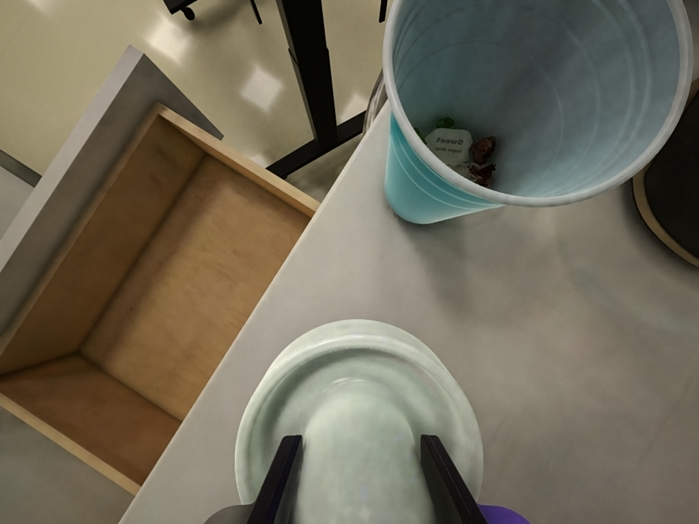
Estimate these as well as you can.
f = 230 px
Q: How far from pixel (x=140, y=74) is pixel (x=188, y=418)?
(1) 24.4 in
(2) 43.8 in
(3) 78.5 in
(4) 13.6 in
A: 4
Q: Quick check: how far is pixel (x=448, y=4) from pixel (x=213, y=350)?
(1) 8.6 in
(2) 12.1 in
(3) 6.1 in
(4) 16.9 in
A: 4
Q: Compare the depth of pixel (x=502, y=60) and pixel (x=188, y=418). Which is farther?
(1) pixel (x=188, y=418)
(2) pixel (x=502, y=60)
A: 1
Q: Does pixel (x=140, y=74) sit beyond the 6 in mark from the camera?
(1) Yes
(2) No
A: 1
Q: For this photo, is pixel (x=213, y=350) or pixel (x=518, y=110) closer to the camera?
(1) pixel (x=518, y=110)
(2) pixel (x=213, y=350)
A: 1
